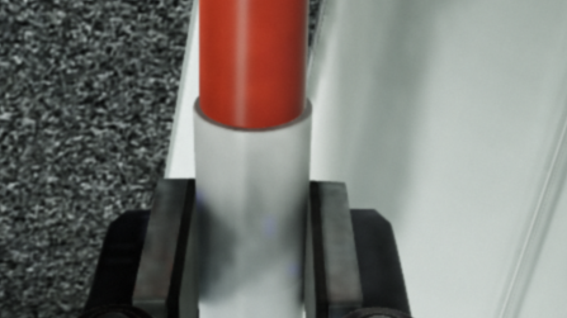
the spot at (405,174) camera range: 25.1 centimeters
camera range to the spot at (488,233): 26.7 centimeters
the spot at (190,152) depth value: 74.3 centimeters
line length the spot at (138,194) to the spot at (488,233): 75.6 centimeters
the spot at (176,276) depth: 14.4 centimeters
